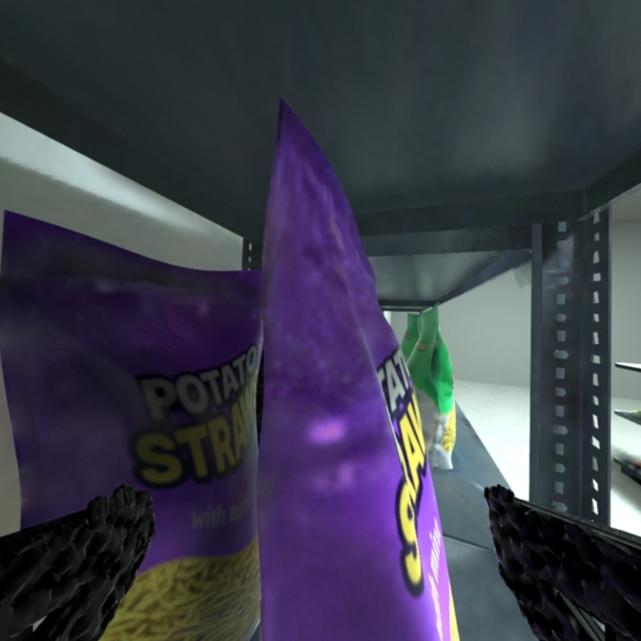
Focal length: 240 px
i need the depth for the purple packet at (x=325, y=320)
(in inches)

~2.7 inches

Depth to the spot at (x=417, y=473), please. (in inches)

~4.9 inches

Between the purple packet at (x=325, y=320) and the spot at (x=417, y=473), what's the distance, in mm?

~106 millimeters

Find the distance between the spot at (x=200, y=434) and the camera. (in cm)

~10.6 centimeters

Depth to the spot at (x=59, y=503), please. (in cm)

~11.1 centimeters

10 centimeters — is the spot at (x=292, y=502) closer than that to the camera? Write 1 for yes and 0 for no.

1

